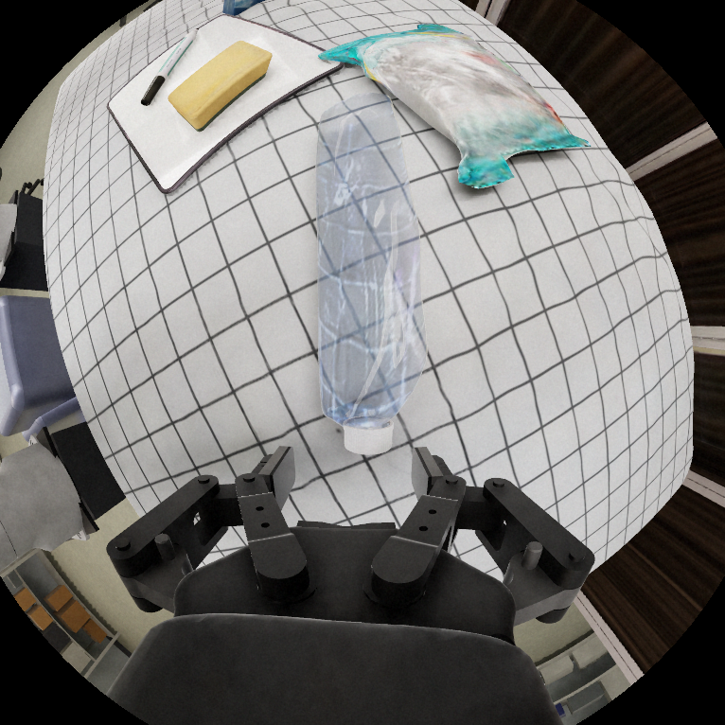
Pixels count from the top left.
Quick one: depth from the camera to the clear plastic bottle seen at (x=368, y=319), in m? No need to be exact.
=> 0.17 meters.
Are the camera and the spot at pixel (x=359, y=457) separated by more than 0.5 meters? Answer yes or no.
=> No.
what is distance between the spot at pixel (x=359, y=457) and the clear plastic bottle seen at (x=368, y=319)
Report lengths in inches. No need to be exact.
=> 4 inches.
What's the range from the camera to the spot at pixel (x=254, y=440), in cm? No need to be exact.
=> 22 centimeters.
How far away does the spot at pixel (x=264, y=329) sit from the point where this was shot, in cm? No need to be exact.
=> 21 centimeters.
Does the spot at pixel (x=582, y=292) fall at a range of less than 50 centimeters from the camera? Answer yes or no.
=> Yes.
